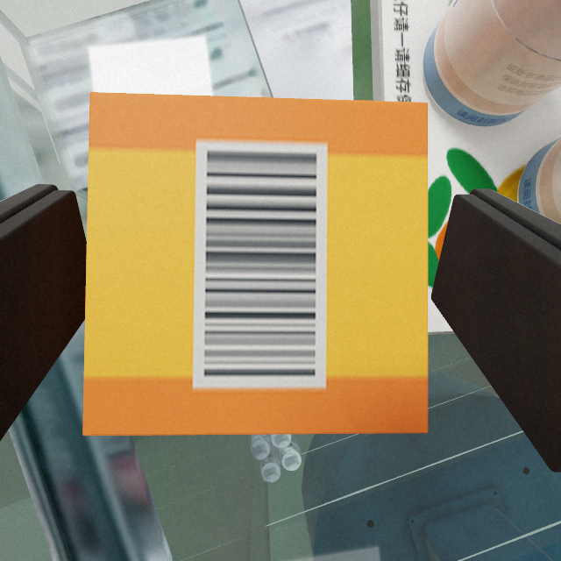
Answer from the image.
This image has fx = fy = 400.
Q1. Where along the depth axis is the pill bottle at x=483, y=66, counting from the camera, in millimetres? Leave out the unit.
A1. 107

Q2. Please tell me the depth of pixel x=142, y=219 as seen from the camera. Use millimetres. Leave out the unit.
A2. 55

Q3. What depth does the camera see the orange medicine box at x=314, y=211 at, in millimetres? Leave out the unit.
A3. 56

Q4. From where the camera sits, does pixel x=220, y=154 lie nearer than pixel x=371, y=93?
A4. Yes.

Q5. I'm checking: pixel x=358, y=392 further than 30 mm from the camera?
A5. Yes.

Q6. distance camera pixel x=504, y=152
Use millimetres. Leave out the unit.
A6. 135

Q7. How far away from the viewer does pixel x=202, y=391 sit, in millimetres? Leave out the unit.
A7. 55

